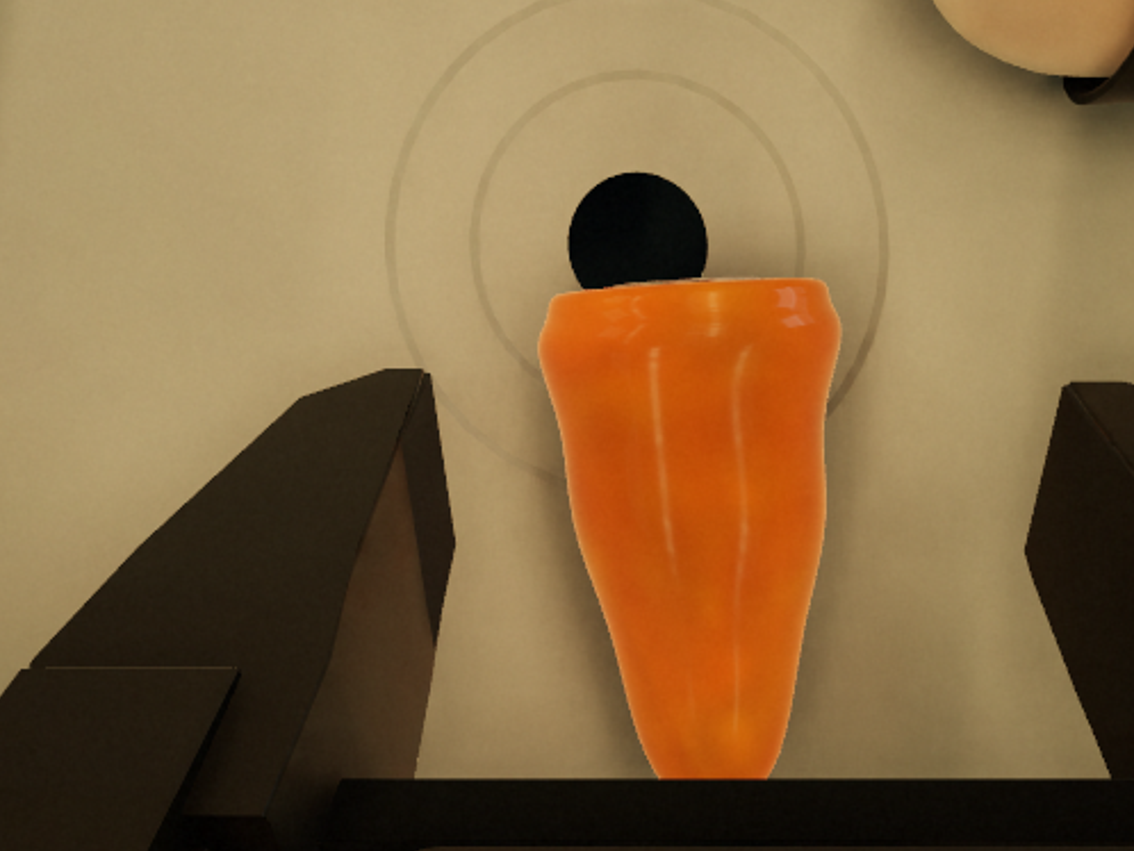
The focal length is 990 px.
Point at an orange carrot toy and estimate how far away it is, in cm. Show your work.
Position in the image: (738, 449)
Edges: (574, 527), (824, 527)
Apparent size = 824 - 574 = 250 px
True size ~ 2.6 cm
Distance from the camera = focal length * true size / apparent size = 990 * 2.6 / 250 = 10.3 cm
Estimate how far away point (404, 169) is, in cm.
12.3
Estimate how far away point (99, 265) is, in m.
0.121
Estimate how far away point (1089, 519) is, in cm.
8.0
